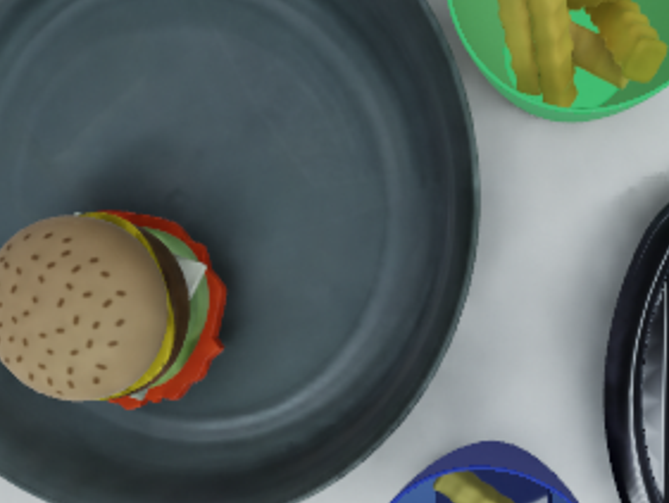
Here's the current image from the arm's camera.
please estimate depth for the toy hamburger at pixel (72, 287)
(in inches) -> 9.3 inches
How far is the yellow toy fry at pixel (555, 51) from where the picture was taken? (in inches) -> 9.1 inches
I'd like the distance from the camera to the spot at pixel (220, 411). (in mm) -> 290 millimetres
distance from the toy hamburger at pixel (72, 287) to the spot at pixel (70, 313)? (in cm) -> 0.9 centimetres
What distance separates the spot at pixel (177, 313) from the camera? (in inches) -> 10.0 inches
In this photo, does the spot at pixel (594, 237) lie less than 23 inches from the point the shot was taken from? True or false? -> true
